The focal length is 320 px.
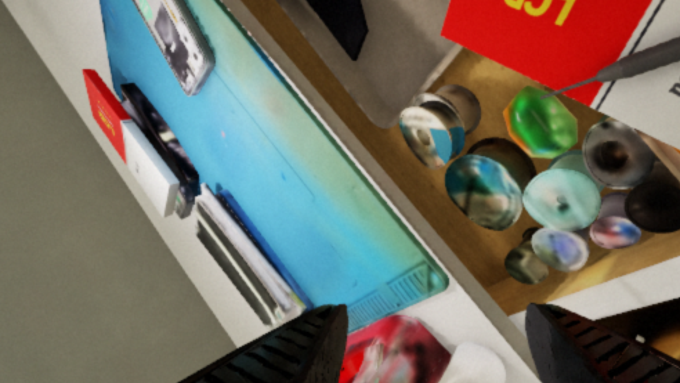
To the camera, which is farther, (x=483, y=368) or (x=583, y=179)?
(x=483, y=368)

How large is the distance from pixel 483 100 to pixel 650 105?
0.118 meters

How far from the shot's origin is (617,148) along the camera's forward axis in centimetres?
14.0

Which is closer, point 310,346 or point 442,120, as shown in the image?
point 310,346

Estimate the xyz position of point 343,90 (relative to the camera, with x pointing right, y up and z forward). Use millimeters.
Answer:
(12, 105, 327)

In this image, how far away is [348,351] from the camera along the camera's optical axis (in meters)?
0.270

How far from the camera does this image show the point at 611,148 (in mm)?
142

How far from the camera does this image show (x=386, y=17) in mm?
252

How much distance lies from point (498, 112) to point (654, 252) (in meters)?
0.131

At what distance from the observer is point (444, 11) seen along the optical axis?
214mm

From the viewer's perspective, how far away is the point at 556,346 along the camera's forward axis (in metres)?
0.056

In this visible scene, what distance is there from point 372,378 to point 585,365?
18.7 cm

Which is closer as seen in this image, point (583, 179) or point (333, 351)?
point (333, 351)

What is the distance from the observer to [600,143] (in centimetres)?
14.1

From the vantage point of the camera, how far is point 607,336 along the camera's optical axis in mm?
52

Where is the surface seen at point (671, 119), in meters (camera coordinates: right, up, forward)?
(0.145, 0.031, 0.106)

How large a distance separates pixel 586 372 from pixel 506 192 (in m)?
0.170
